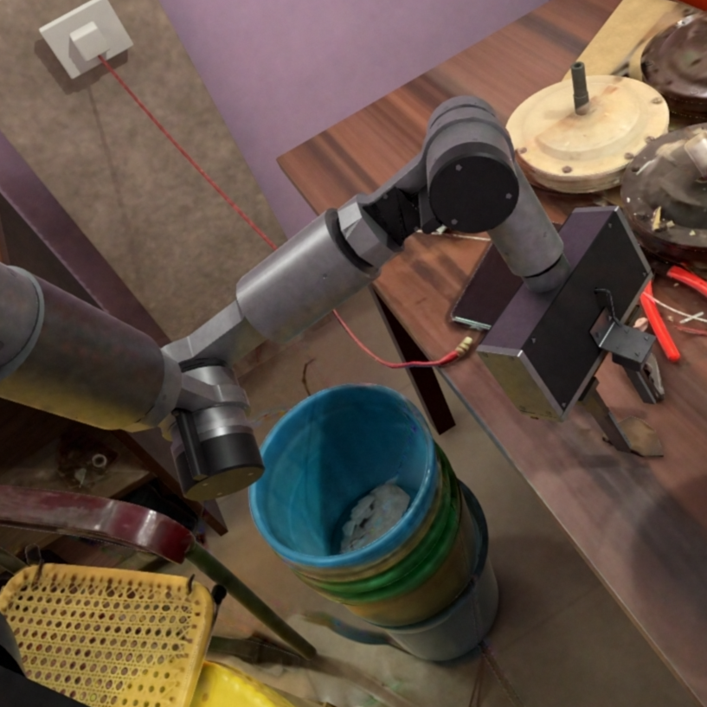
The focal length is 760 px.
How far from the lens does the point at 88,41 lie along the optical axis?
1.231 meters

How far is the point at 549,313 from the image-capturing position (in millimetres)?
555

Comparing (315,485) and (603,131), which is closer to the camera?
(603,131)

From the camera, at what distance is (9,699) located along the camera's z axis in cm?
16.0

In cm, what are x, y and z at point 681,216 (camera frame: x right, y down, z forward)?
(32.3, -13.5, 74.1)

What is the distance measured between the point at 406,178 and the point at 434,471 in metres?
0.572

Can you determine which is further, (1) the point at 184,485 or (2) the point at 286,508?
(2) the point at 286,508

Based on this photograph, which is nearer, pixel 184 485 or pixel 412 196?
pixel 412 196

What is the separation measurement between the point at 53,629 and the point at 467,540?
60.8 centimetres

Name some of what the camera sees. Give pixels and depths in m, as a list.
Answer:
- red handled pliers (656,324): 0.740 m
- blue bucket (371,446): 1.186 m
- green bucket (414,580): 1.035 m
- yellow mesh chair (16,513): 1.010 m

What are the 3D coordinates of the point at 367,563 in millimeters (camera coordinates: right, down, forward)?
(17, 262, 962)

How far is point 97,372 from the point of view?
1.403ft

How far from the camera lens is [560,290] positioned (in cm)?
56.2

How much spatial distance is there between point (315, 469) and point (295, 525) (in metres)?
0.092

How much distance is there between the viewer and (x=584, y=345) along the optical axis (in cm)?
58.4

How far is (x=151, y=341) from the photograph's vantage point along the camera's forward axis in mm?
487

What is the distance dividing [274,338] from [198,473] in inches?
4.28

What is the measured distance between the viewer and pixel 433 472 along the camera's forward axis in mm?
977
